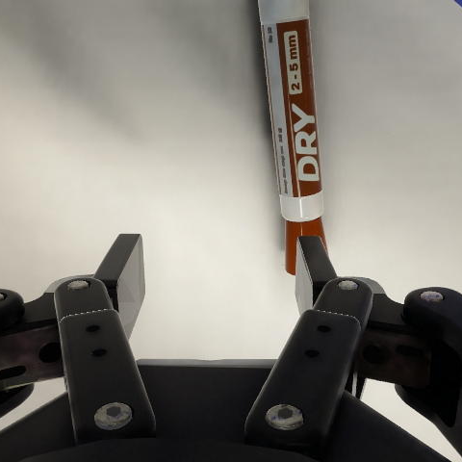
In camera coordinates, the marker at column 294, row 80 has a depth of 21 cm.
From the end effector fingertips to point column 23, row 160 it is 10 cm.
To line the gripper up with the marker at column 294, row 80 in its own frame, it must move 5 cm up.
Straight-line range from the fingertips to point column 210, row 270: 7 cm.
